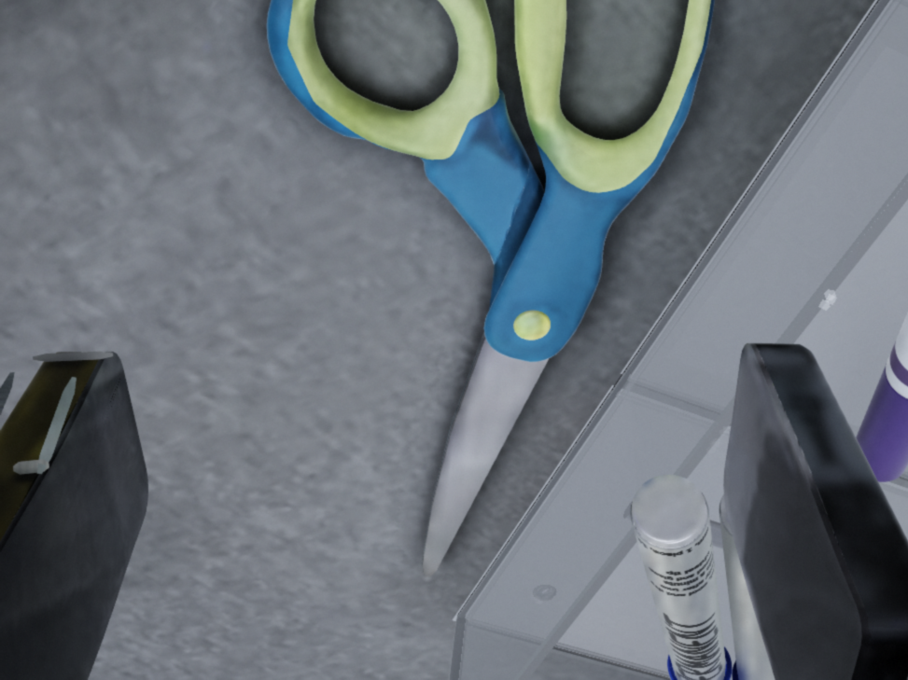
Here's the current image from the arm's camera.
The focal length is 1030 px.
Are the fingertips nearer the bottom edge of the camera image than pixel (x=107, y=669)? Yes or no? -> No
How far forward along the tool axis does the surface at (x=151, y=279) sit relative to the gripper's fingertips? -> Approximately 12 cm
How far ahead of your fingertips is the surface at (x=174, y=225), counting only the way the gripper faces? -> Approximately 12 cm
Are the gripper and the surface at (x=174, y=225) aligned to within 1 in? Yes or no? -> No
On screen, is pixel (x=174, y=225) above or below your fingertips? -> Above
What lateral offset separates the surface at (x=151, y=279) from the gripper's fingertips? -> 7 cm left
